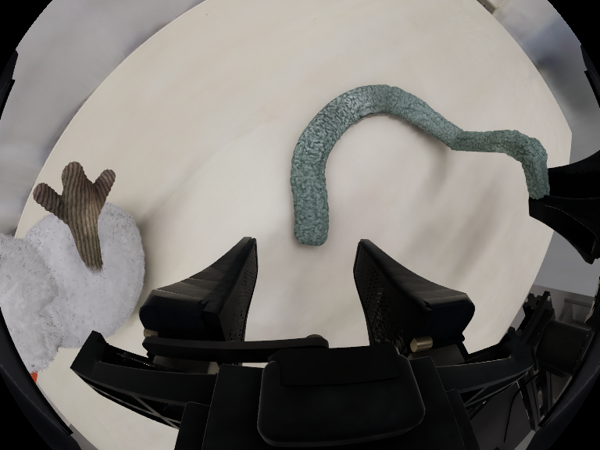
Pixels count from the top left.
<question>At what distance from the camera does the surface at (408,134) appear?
Options: 0.145 m | 0.228 m</question>
<answer>0.228 m</answer>
<question>From the camera's point of view, which is nearer: the surface at (151,402) or the green scarf at (311,185)?
Options: the surface at (151,402) | the green scarf at (311,185)</question>
<answer>the surface at (151,402)</answer>
<question>Could you tell me how far apart the surface at (511,269) and the green scarf at (311,185) really are?
Options: 0.717 m | 0.330 m | 1.556 m</question>
<answer>0.330 m</answer>
<question>What distance is the surface at (332,270) from the camera at?
Options: 0.373 m | 0.220 m</question>
<answer>0.220 m</answer>
<question>What's the depth of the surface at (511,269) in this frame?
Options: 0.242 m | 0.127 m</question>
<answer>0.242 m</answer>
<question>At what distance from the camera does the surface at (392,143) appear?
Options: 0.071 m | 0.227 m | 0.127 m | 0.405 m</question>
<answer>0.227 m</answer>
